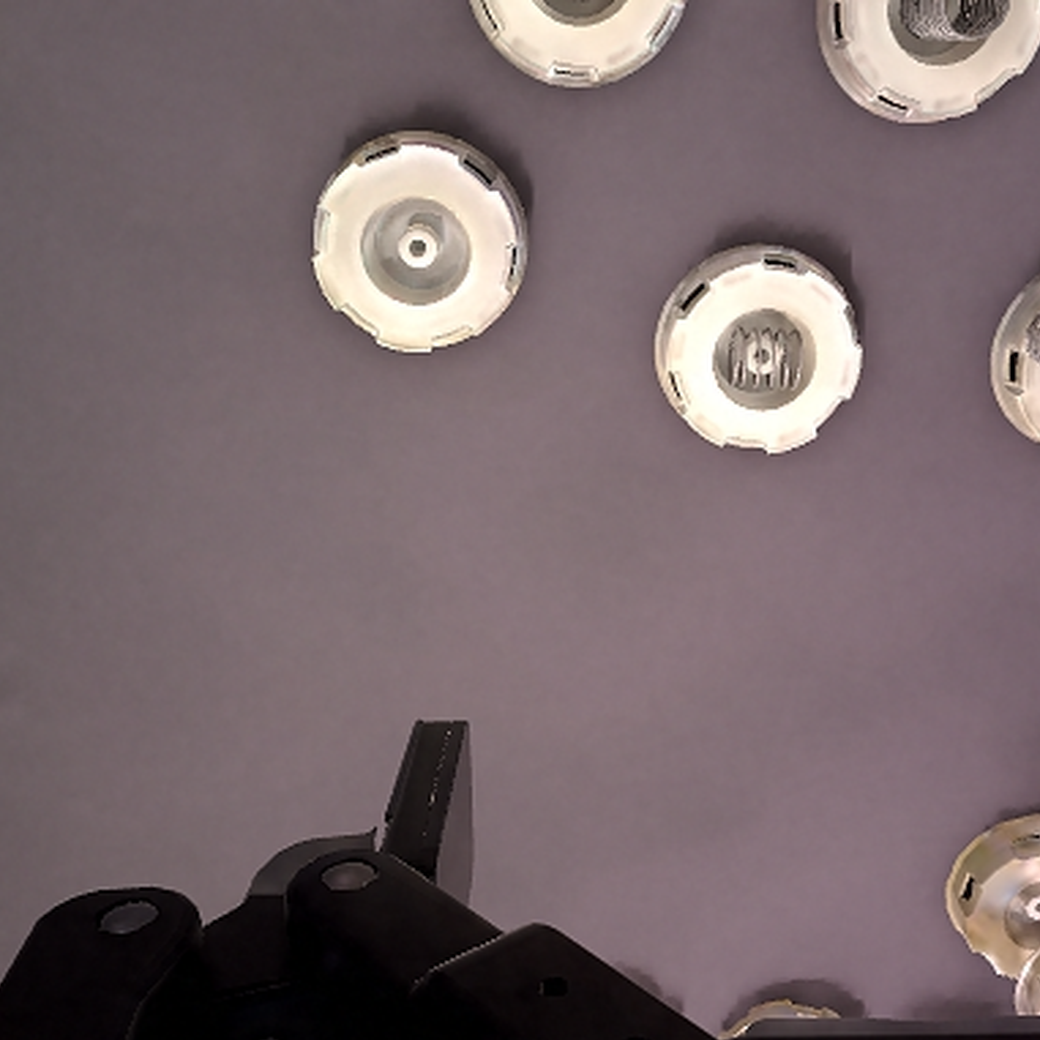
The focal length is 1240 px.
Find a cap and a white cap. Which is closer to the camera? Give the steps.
Cap: pixel (1033, 885), depth ≈ 47.5 cm
White cap: pixel (383, 252), depth ≈ 38.0 cm
Compare the depths: 38.0 < 47.5
Closer to the camera: white cap
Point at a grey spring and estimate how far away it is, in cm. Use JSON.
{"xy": [1035, 350], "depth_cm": 38.0}
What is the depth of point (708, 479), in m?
0.418
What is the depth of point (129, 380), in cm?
39.6
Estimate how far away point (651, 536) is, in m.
0.424
